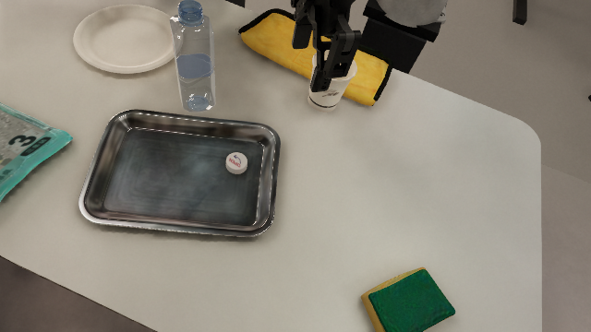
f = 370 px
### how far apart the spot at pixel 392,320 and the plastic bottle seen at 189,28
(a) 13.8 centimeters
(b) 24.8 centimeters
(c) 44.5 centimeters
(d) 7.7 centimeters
(c) 44.5 centimeters

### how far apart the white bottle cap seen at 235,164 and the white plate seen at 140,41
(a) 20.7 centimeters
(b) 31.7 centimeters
(b) 31.7 centimeters

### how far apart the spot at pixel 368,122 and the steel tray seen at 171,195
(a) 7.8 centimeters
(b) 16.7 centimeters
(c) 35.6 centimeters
(c) 35.6 centimeters

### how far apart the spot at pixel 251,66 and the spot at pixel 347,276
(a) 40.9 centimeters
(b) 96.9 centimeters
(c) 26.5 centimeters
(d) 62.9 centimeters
(a) 40.9 centimeters

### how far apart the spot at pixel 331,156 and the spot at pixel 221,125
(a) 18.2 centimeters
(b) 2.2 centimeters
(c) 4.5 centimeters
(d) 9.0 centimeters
(a) 18.2 centimeters

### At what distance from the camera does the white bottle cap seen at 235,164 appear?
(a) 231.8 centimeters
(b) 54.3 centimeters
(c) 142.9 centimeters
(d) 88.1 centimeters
(b) 54.3 centimeters

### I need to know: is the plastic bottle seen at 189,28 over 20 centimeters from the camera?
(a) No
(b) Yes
(b) Yes

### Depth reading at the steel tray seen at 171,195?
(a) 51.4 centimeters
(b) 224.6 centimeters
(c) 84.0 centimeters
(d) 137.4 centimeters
(a) 51.4 centimeters

